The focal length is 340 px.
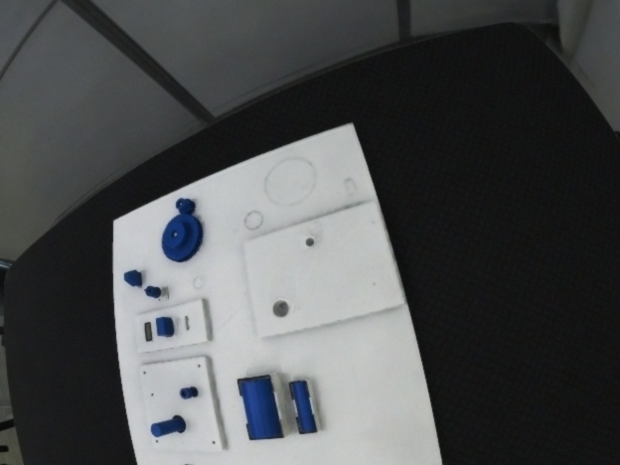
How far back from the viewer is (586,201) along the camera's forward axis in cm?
27.7

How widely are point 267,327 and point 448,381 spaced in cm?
18.6

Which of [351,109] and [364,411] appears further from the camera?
[351,109]

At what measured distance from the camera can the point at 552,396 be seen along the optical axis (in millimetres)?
236

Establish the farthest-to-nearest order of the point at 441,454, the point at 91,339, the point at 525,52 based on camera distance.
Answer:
the point at 91,339
the point at 525,52
the point at 441,454

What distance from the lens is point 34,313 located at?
0.497 metres

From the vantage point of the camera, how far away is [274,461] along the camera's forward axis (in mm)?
293

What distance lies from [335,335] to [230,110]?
1.345 m

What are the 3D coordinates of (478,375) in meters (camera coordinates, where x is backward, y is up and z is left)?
(-0.269, -0.133, -0.159)

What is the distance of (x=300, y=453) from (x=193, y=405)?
0.133 metres

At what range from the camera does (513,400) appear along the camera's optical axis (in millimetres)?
250

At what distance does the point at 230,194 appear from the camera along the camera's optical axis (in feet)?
1.327

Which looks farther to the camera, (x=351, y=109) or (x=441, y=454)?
(x=351, y=109)

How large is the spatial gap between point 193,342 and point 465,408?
0.298 m

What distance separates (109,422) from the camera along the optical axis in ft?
1.227

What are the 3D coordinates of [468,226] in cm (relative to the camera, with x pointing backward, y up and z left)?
(-31.4, 0.8, -16.0)

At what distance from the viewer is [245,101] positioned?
4.628ft

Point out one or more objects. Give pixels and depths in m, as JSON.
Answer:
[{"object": "blue peg", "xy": [172, 427], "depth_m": 0.306}, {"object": "thin blue rod", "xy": [306, 414], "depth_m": 0.287}, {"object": "large blue gear", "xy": [192, 228], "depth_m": 0.395}, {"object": "large blue cylinder", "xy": [257, 406], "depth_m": 0.285}, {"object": "light stand", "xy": [2, 448], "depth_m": 0.491}]
